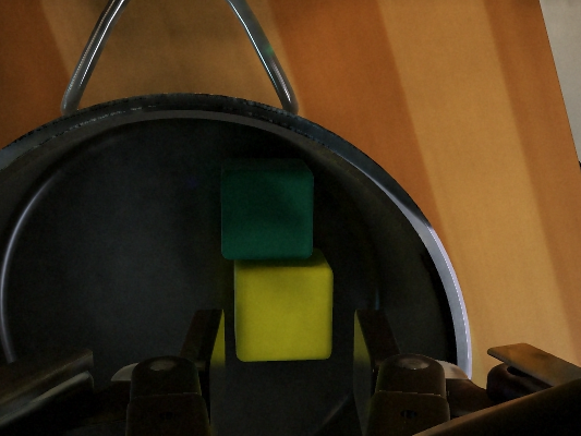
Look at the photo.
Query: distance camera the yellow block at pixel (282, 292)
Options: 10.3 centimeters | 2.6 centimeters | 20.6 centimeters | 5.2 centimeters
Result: 20.6 centimeters
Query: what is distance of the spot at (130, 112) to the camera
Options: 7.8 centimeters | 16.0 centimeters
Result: 16.0 centimeters
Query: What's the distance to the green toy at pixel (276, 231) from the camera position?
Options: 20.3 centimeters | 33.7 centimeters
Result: 20.3 centimeters
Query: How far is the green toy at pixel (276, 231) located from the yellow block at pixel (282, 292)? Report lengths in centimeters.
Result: 1.7 centimeters
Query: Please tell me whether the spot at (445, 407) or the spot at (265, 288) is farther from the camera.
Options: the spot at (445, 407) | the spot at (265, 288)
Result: the spot at (265, 288)
